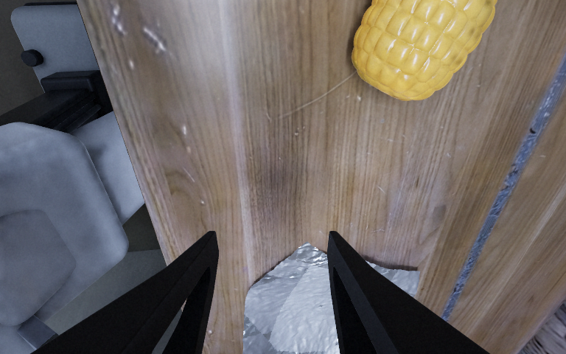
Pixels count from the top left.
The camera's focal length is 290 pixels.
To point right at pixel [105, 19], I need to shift fourteen centimetres left and eight centimetres up.
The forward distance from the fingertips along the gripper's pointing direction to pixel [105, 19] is seventeen centimetres.
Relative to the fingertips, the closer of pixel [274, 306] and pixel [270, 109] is pixel [270, 109].
